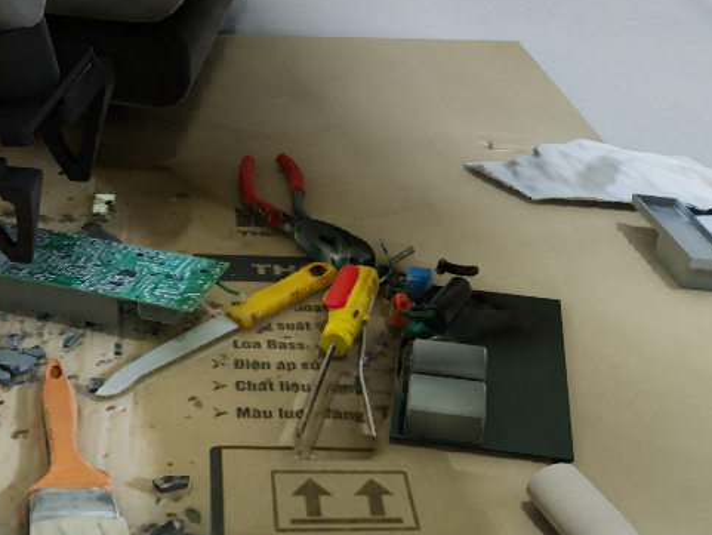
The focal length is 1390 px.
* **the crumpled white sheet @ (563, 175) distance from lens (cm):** 114.0
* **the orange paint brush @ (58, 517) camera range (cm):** 71.1
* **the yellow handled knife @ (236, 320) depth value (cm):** 91.4
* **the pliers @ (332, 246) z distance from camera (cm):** 102.6
